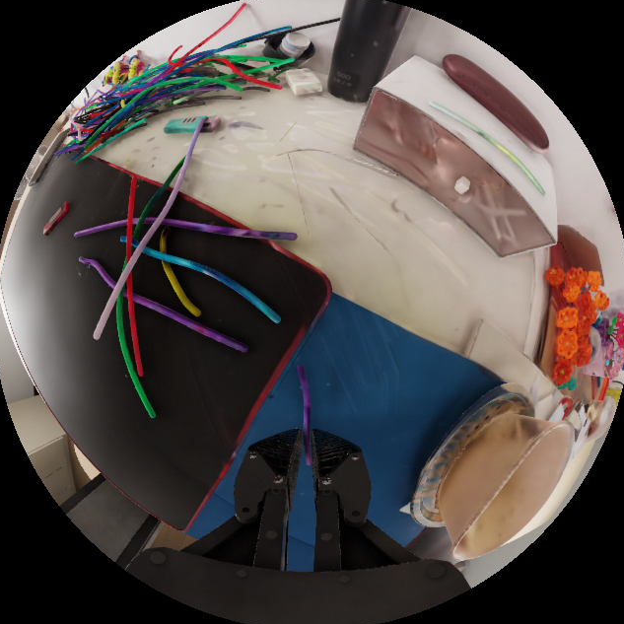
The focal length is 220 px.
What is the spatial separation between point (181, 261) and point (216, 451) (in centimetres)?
17.5

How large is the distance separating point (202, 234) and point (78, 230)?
218 millimetres

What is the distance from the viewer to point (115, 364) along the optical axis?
0.160 m

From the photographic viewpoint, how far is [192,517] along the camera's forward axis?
0.161 metres

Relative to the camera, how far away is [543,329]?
190 mm

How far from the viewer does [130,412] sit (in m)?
0.160

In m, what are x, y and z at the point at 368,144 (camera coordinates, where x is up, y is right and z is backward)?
(0.168, 0.056, -0.171)

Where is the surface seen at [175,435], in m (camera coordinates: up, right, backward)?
(-0.121, -0.133, -0.164)

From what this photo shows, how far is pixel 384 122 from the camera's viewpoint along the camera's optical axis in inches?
5.31

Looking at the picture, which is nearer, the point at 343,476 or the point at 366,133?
the point at 343,476

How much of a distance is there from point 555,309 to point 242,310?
438 mm

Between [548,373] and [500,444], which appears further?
[548,373]

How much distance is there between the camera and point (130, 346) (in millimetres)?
163

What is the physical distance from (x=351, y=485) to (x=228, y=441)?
13.9 cm

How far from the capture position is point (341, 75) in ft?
0.496

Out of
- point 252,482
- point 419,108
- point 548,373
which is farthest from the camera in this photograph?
point 548,373

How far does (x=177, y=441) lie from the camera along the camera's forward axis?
16.3 cm
